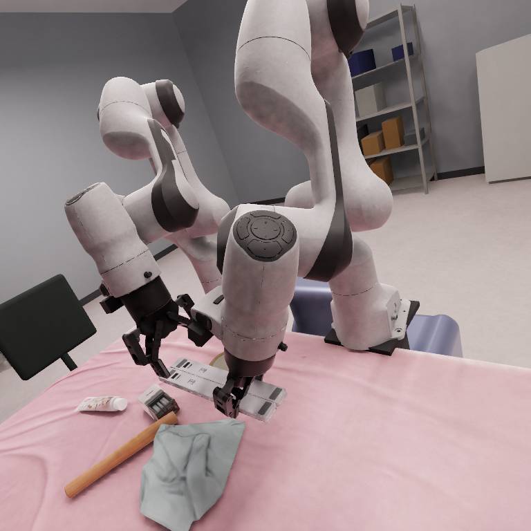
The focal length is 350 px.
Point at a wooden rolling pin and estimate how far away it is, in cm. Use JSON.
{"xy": [171, 419], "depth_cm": 78.0}
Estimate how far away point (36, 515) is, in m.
0.686
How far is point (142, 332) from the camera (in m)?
0.589
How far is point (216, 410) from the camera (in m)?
0.791
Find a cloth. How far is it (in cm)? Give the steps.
Pixel: (195, 478)
Opposite edges: (167, 528), (202, 422)
Size in the image = √((202 - 167)² + (528 - 422)²) = 112 px
Real size ≈ 20.6 cm
Depth = focal length × real size / size in the image = 350 × 20.6 / 112 = 64.4 cm
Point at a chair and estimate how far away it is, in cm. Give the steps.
Pixel: (43, 340)
Opposite edges: (23, 292), (58, 358)
Size in the image = √((58 - 23)² + (358 - 292)²) = 75 px
Real size ≈ 35.5 cm
Depth = focal length × real size / size in the image = 350 × 35.5 / 75 = 165.7 cm
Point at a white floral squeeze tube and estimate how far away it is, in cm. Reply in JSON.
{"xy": [103, 406], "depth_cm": 90.0}
